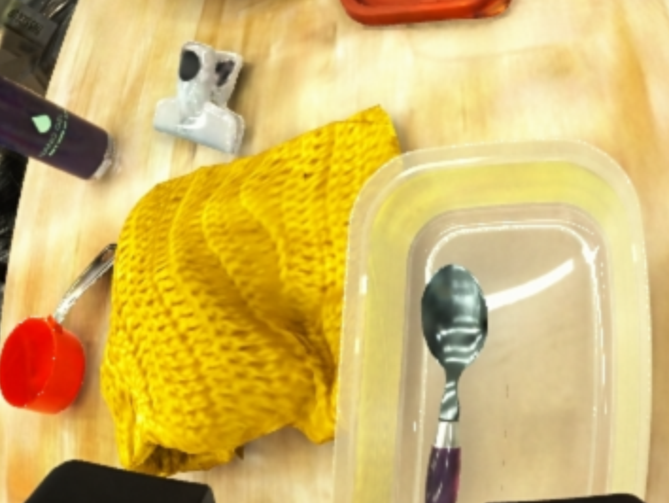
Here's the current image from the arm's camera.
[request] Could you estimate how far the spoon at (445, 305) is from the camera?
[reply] approximately 23.0 cm
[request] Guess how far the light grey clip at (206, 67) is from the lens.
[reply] approximately 30.8 cm
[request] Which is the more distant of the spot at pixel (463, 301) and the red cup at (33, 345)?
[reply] the red cup at (33, 345)
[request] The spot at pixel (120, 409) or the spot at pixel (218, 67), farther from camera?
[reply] the spot at pixel (218, 67)
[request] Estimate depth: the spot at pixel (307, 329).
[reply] approximately 25.0 cm
